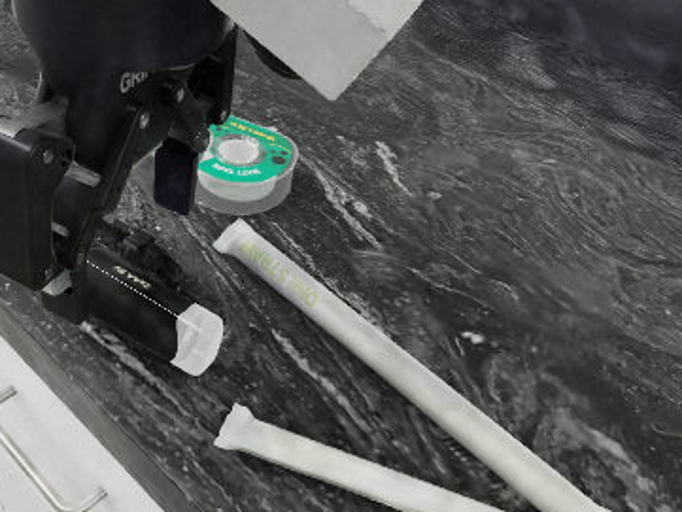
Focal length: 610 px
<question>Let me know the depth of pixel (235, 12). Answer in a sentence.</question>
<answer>The depth at pixel (235, 12) is 13.7 cm.</answer>
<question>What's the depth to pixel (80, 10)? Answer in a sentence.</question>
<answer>From the viewpoint of this photo, pixel (80, 10) is 17.4 cm away.</answer>
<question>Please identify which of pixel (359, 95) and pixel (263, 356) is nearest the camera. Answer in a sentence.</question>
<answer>Weighing pixel (359, 95) against pixel (263, 356) for camera distance, the nearer is pixel (263, 356).</answer>
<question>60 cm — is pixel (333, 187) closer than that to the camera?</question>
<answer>yep</answer>
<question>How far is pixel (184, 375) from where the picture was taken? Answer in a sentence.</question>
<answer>Looking through the camera, pixel (184, 375) is about 28.5 cm away.</answer>
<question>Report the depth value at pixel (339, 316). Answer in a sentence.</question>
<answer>From the lens, pixel (339, 316) is about 31.9 cm away.</answer>
